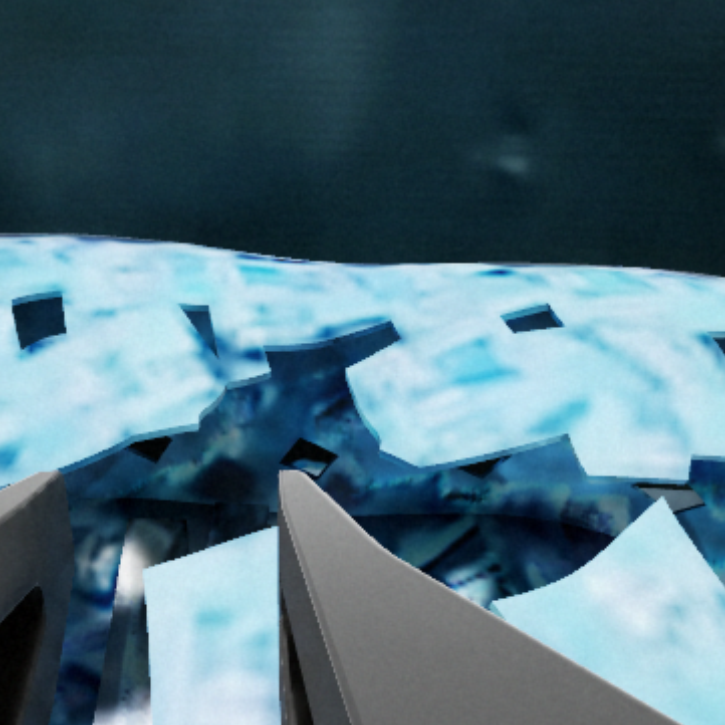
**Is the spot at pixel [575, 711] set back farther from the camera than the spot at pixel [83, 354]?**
no

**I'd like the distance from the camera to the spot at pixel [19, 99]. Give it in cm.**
18

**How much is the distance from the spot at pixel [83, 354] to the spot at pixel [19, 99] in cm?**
6

